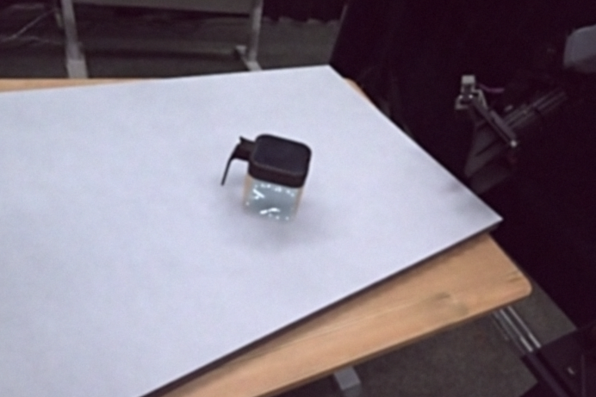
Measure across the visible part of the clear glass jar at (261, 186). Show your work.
Actual span ≈ 11.1 cm
Edges: (253, 217), (276, 136)
Span in the image = √((276 - 253)² + (217 - 136)²) = 84 px
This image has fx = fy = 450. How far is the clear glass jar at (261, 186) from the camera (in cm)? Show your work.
Distance = focal length · actual span / span in the image = 450 · 11.1 / 84 = 59.5 cm
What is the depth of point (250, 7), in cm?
214.1
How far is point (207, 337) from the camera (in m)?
0.466
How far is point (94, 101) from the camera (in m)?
0.684
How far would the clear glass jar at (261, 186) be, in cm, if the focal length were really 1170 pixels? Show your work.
Distance = focal length · actual span / span in the image = 1170 · 11.1 / 84 = 154.6 cm
